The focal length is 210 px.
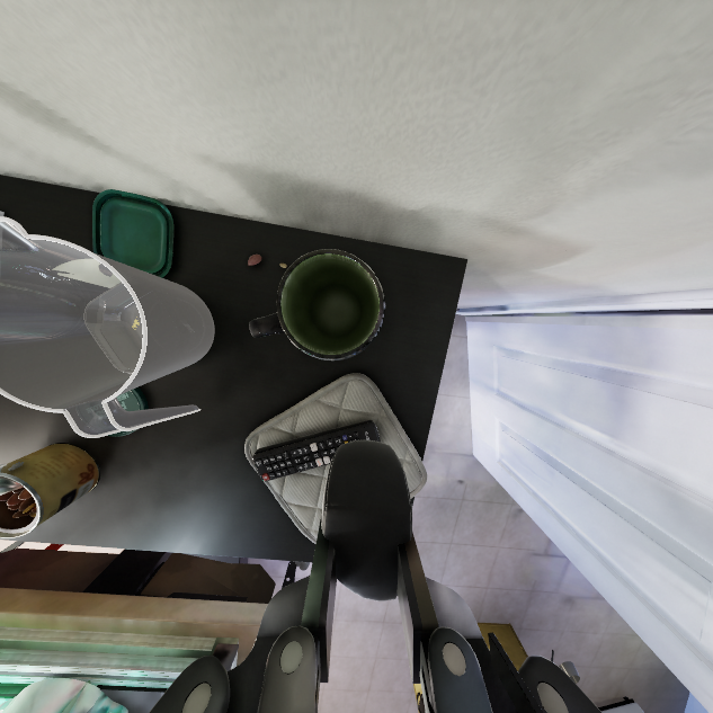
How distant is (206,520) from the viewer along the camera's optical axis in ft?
1.083

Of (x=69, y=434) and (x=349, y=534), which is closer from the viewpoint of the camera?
(x=349, y=534)

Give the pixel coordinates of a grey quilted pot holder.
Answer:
(348, 391)

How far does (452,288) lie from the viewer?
283 mm

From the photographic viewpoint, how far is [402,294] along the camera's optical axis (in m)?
0.282

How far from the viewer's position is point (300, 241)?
265 mm

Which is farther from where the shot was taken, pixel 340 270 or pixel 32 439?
pixel 32 439

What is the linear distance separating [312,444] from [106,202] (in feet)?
1.211

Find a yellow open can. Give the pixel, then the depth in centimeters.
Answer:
(73, 466), 28.1 centimeters

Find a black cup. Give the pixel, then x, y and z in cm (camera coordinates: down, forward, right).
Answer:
(323, 302), at (-6.9, 27.2, -4.1)

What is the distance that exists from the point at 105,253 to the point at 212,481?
0.325 metres

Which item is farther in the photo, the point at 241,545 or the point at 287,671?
the point at 241,545

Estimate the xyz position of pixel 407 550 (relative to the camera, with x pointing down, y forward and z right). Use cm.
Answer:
(7.2, 7.9, 1.9)

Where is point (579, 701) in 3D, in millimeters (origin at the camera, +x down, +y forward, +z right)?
(74, 46, 48)

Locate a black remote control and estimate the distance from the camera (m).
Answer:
(311, 451), 0.275 m

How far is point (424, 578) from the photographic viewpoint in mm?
70

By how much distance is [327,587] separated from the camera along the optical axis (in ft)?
0.223

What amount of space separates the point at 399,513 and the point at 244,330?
0.274m

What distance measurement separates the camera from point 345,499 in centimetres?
8.5

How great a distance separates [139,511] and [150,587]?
0.261 m

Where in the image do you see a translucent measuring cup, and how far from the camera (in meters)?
(36, 337), 0.192 meters

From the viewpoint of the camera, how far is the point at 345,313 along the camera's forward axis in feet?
0.903
